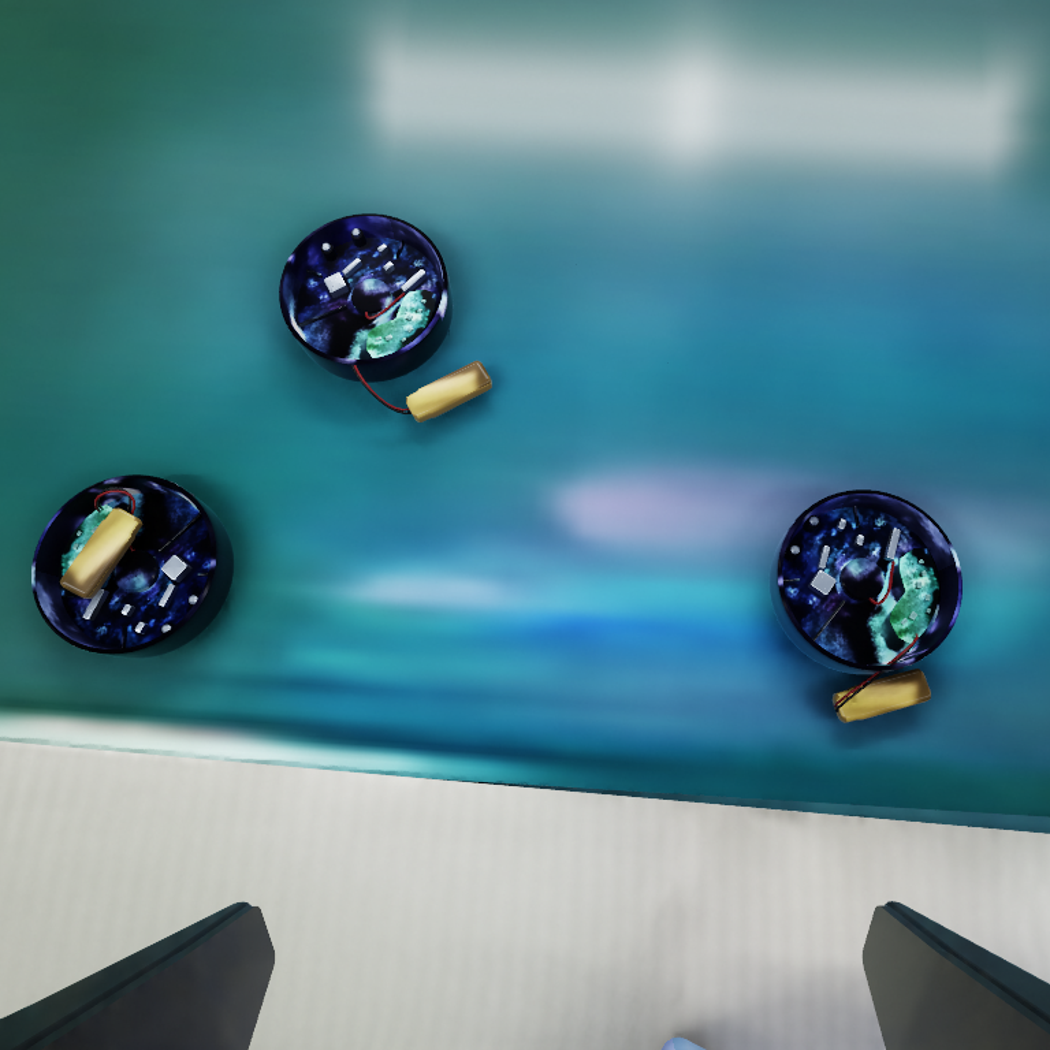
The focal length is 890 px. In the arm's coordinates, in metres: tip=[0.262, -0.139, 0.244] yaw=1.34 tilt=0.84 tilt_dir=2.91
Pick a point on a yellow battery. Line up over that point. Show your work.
Yellow battery: at (423, 409)
Going straight down, the gripper lands at: (580, 830)
Offset right in the picture: about -0.052 m
Offset up in the picture: about 0.133 m
Picture right, in the arm's axes = (cos(yaw), sin(yaw)) = (cos(1.34), sin(1.34)) = (0.229, 0.973)
Picture up, in the arm's axes = (-sin(yaw), cos(yaw)) = (-0.973, 0.229)
Move = offset right * picture right + offset up * picture up = -0.052 * (0.229, 0.973) + 0.133 * (-0.973, 0.229) = (-0.141, -0.020) m
Goal = tip + move = (0.262, -0.139) + (-0.141, -0.020) = (0.121, -0.159) m
Length of the move = sqrt((-0.141)^2 + (-0.020)^2) = 0.142 m
Lined up before moving (within 0.02 m)? 0.142 >= 0.02, so no
